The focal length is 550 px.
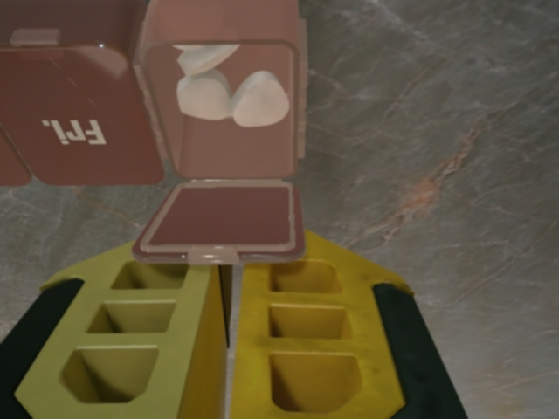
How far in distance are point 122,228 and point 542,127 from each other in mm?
128

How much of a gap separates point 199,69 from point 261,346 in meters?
0.057

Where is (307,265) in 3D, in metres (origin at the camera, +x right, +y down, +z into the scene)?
(0.005, 0.009, 0.091)

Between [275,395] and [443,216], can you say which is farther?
[443,216]

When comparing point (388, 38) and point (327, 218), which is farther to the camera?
point (327, 218)

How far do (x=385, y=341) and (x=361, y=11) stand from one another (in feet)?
0.227

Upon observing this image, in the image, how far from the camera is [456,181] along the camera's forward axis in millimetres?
159

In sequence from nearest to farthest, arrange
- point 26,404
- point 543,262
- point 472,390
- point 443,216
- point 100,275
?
1. point 26,404
2. point 100,275
3. point 443,216
4. point 543,262
5. point 472,390

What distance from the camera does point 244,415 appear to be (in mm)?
59

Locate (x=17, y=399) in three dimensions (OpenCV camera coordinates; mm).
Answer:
(-30, 22, 64)

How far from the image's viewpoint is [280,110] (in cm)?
12.2

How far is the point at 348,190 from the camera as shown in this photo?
0.534ft

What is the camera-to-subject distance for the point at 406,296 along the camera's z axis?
81mm

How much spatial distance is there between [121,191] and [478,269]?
131 millimetres

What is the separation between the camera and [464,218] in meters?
0.176

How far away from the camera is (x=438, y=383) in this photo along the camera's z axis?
6.4 cm

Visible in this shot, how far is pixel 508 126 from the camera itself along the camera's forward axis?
0.456ft
